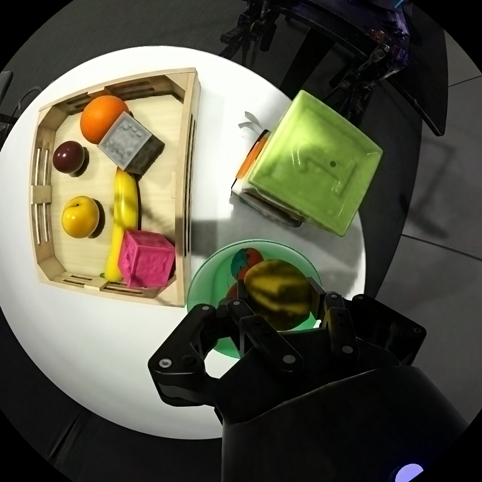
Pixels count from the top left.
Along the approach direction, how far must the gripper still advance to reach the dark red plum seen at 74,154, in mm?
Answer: 68 millimetres
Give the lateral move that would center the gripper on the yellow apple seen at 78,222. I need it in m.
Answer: 0.237 metres to the left
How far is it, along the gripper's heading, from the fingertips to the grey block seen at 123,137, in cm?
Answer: 5.4 centimetres
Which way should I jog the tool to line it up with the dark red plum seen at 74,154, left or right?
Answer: left
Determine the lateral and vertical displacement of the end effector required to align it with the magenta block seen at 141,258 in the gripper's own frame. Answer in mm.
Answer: 139 millimetres to the left; 11 millimetres up
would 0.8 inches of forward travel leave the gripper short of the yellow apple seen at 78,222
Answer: yes
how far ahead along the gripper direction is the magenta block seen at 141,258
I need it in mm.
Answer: 43 millimetres
